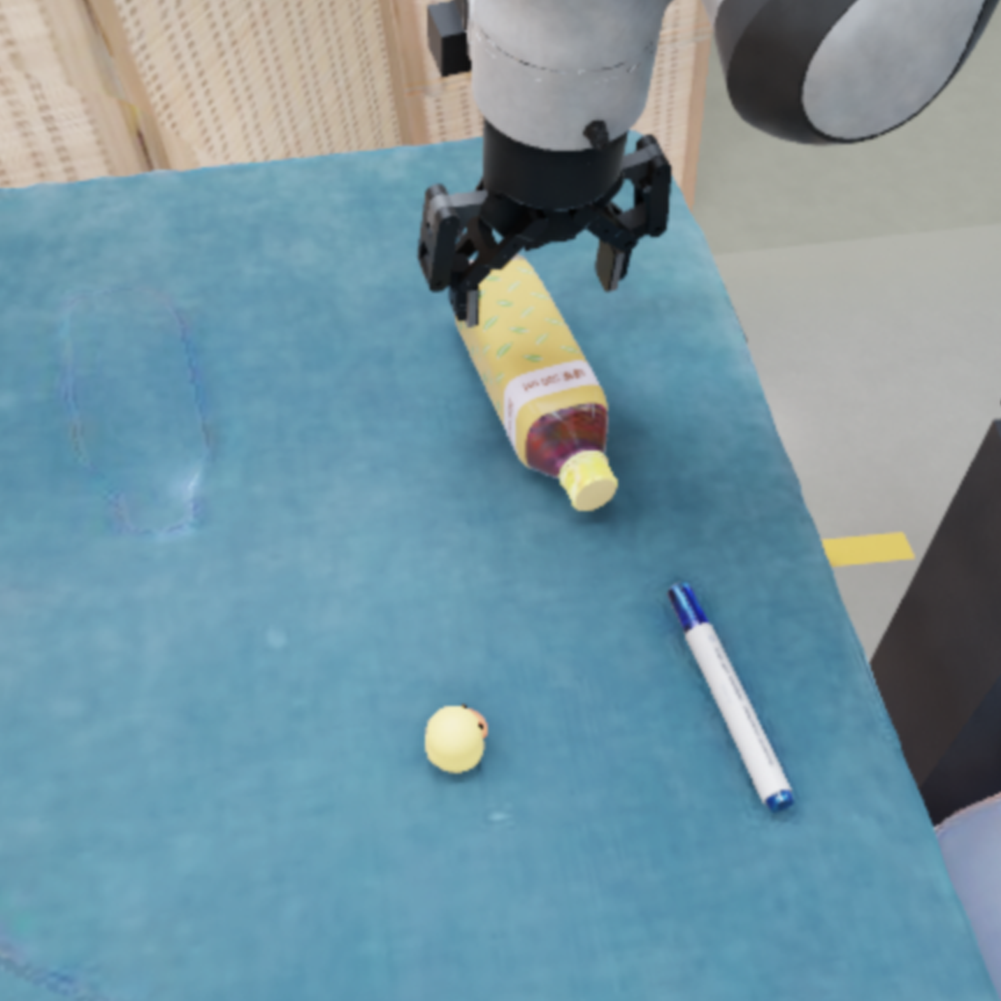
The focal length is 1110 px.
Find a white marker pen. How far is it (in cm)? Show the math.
Location: (753, 751)
Edges: (697, 624), (783, 810)
Apparent size = √((783 - 697)² + (810 - 624)²) = 205 px
Real size ≈ 11.7 cm
Depth = focal length · real size / apparent size = 1110 · 11.7 / 205 = 63.4 cm
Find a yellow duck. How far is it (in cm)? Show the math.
Location: (467, 728)
Edges: (449, 770), (462, 704)
Apparent size = √((462 - 449)² + (770 - 704)²) = 67 px
Real size ≈ 3.7 cm
Depth = focal length · real size / apparent size = 1110 · 3.7 / 67 = 61.3 cm
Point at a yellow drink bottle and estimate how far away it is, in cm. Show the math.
Location: (537, 384)
Edges: (488, 391), (577, 346)
Apparent size = √((577 - 488)² + (391 - 346)²) = 100 px
Real size ≈ 7.0 cm
Depth = focal length · real size / apparent size = 1110 · 7.0 / 100 = 77.7 cm
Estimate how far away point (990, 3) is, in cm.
41.0
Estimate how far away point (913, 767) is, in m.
0.941
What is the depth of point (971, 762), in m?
0.892
